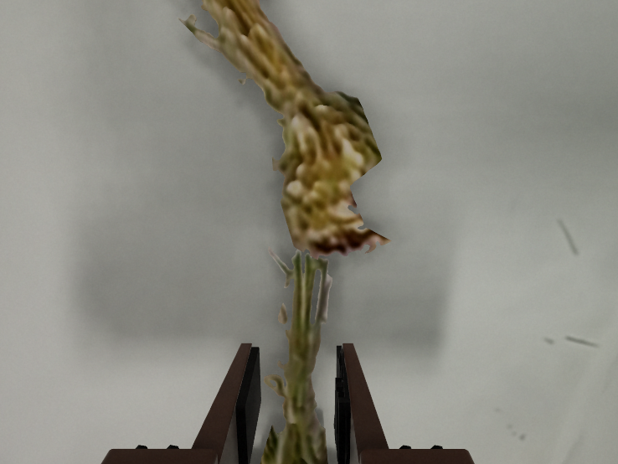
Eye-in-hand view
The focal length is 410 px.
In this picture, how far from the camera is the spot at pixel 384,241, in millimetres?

It's about 162 mm away.

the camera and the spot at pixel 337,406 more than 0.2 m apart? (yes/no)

no

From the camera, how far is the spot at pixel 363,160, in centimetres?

15 cm.

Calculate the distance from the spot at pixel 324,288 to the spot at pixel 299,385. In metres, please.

Around 0.04 m, point to point.

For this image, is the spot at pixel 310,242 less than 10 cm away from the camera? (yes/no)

no

